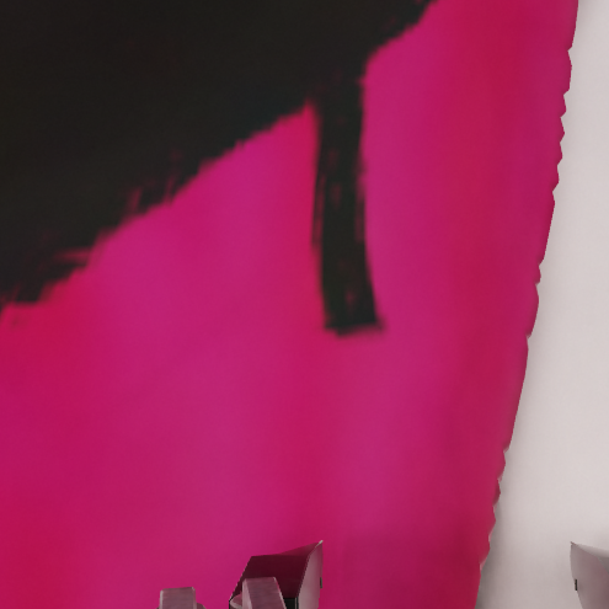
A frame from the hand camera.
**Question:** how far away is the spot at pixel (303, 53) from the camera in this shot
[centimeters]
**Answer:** Approx. 28.8 cm.

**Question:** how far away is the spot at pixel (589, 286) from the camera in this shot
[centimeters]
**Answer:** Approx. 27.0 cm.

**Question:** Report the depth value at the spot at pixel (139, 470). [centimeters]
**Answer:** Approx. 25.7 cm.

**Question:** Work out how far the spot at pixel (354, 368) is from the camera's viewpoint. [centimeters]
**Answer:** Approx. 25.6 cm.

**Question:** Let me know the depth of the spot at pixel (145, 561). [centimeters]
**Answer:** Approx. 24.6 cm.

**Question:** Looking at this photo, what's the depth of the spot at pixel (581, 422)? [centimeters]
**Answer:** Approx. 25.9 cm.

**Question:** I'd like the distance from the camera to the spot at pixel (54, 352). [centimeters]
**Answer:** Approx. 26.8 cm.

